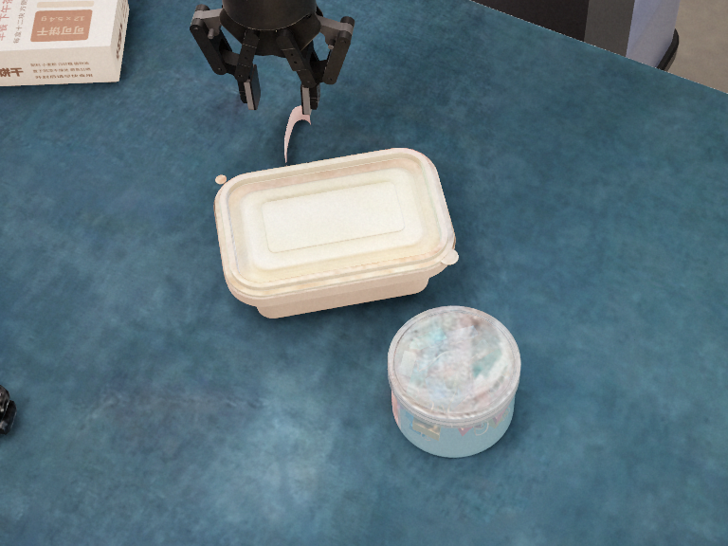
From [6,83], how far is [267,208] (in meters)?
0.340

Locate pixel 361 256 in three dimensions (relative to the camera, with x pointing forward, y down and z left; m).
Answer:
(1.077, -0.013, 0.002)

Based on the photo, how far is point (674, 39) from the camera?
205.0 centimetres

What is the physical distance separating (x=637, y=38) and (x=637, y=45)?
0.52 inches

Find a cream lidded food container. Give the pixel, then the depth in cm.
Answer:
(351, 296), 111.0 cm

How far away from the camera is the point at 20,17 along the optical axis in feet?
4.172

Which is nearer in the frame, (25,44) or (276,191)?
(276,191)

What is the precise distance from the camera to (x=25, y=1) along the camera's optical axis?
1.283 metres

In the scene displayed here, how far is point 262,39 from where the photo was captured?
111.6cm

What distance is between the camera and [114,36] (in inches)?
49.71

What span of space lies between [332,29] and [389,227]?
0.168 m

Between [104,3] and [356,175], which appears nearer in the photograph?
[356,175]

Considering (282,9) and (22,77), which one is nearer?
(282,9)

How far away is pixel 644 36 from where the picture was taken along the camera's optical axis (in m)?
1.846

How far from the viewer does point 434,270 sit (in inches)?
42.31

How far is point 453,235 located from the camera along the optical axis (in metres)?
1.086

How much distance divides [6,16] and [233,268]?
1.279 ft

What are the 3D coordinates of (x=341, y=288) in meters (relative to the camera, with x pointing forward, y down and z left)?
(1.069, 0.012, 0.018)
